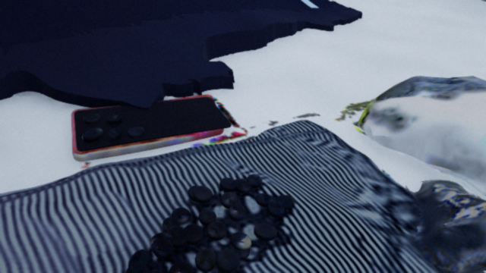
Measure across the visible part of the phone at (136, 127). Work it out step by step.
True span ≈ 15.1 cm
Endpoints: (72, 136), (225, 117)
Span in pixels = √((225 − 72)² + (136 − 117)²) = 154 px
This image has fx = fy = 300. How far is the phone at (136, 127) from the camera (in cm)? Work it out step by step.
Depth = focal length × true span / span in pixels = 300 × 15.1 / 154 = 29.4 cm
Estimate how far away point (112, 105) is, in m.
0.328
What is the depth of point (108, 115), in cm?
30.8
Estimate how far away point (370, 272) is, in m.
0.205
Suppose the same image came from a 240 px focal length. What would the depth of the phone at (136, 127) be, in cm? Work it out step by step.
Depth = focal length × true span / span in pixels = 240 × 15.1 / 154 = 23.5 cm
